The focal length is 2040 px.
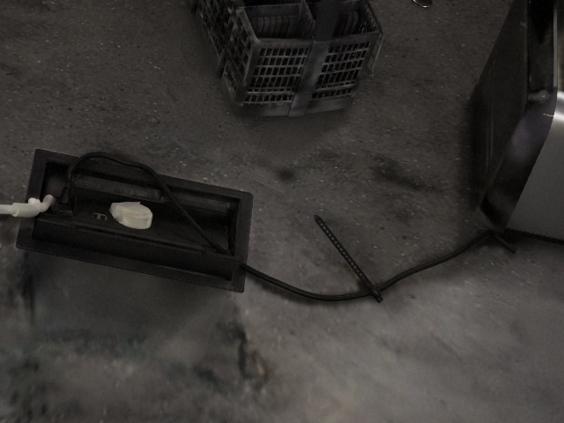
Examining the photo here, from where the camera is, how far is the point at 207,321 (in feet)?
6.524

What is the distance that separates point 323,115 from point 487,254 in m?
0.241

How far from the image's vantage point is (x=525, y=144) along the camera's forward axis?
81.30 inches

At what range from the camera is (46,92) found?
7.038 ft

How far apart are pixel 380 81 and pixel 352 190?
0.178 metres

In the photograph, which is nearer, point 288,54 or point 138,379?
point 138,379

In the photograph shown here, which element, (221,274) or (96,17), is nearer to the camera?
(221,274)

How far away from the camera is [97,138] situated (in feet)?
6.946

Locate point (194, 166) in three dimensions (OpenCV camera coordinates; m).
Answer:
(-0.091, -0.047, 2.123)

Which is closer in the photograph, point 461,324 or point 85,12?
point 461,324

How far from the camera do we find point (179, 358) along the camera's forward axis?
1950mm

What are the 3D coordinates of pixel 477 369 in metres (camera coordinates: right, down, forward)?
(0.194, 0.157, 2.026)

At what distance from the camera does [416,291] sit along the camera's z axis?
207.7 cm

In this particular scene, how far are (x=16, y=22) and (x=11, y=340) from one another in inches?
17.12

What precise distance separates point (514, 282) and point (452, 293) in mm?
74

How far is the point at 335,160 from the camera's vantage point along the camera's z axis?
2.175 m

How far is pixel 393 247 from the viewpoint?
2.111 m
